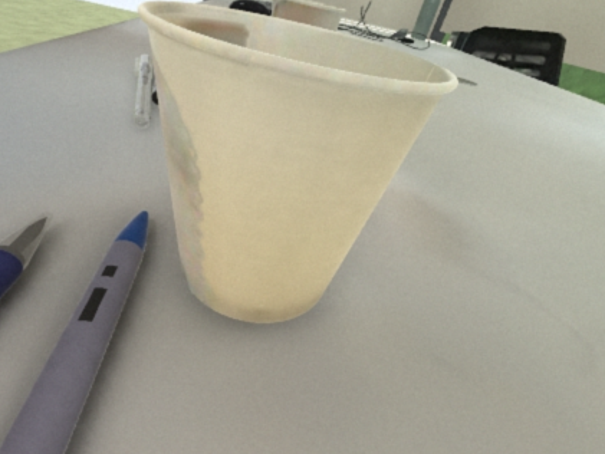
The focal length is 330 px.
**Please tell me the depth of the white paper cup at x=268, y=142 as seen from the camera. Give it in inches. A rough figure will do. Just the number.**
2

**Along the viewing direction, how far away is the grey-green water bottle at x=421, y=23, in inches? A rough figure will do. Just the number.**
59

**What's the camera depth reading for point x=203, y=203, in inches? A rough figure will do. Just the number.**
3

**Which lies at a shorter distance from the camera: point x=397, y=135 or point x=232, y=17?**
point x=397, y=135

